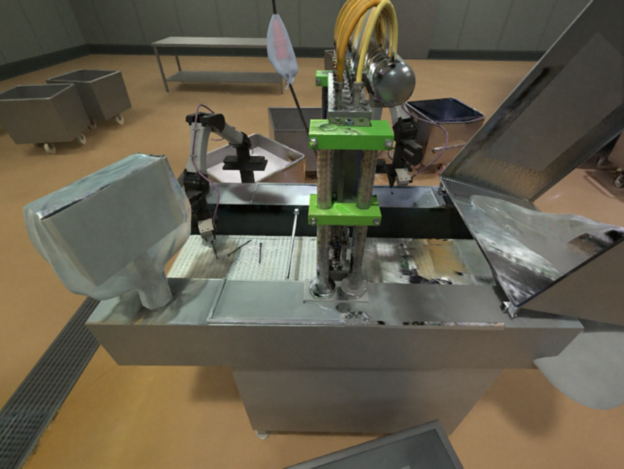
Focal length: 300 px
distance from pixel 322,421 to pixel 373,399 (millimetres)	299
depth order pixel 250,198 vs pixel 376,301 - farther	pixel 250,198
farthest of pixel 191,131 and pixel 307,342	pixel 191,131
